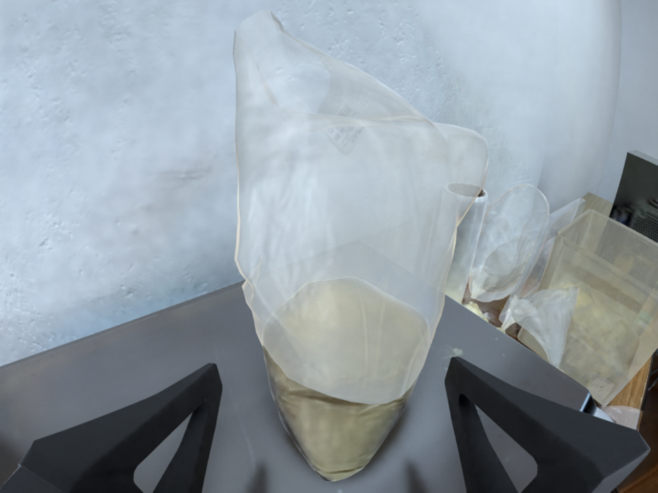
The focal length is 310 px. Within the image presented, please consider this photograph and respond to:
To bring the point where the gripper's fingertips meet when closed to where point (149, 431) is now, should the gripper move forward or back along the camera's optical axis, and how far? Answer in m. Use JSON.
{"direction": "back", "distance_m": 0.050}

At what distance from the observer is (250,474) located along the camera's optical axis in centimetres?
11.1

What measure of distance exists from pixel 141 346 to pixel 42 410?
0.093m

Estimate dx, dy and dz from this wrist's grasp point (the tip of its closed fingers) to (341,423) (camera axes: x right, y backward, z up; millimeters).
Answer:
(4, -6, -25)

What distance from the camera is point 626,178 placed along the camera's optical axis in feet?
1.389

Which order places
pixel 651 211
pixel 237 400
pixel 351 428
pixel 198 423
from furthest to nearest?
pixel 651 211 > pixel 237 400 > pixel 351 428 > pixel 198 423

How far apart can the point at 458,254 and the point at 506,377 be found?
0.268 metres

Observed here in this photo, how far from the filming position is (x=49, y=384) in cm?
13.6

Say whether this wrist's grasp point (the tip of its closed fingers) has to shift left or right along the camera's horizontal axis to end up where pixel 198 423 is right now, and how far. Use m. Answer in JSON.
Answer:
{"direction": "left", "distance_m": 0.048}

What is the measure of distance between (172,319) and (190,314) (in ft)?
0.049

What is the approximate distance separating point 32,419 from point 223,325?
0.162m

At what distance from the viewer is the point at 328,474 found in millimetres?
111

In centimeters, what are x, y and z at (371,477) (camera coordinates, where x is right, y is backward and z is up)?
(1.9, -11.0, -10.5)

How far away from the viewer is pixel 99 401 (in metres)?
0.135

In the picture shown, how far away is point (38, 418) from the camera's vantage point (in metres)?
0.111

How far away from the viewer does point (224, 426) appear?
0.134 m

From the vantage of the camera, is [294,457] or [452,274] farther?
[452,274]

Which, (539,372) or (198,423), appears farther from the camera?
(539,372)

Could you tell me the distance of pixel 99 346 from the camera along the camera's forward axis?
0.576ft

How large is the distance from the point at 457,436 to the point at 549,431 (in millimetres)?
52

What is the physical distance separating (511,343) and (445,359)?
2.07 inches

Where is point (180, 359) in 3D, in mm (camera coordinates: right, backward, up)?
(-96, -173, -73)

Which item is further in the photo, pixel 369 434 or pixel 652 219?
pixel 652 219

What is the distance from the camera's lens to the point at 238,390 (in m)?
0.155

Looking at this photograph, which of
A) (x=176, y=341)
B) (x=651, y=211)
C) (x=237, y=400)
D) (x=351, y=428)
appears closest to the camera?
(x=351, y=428)

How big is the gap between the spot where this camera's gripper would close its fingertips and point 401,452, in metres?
0.061

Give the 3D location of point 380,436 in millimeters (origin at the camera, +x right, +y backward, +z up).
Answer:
(23, -119, -86)
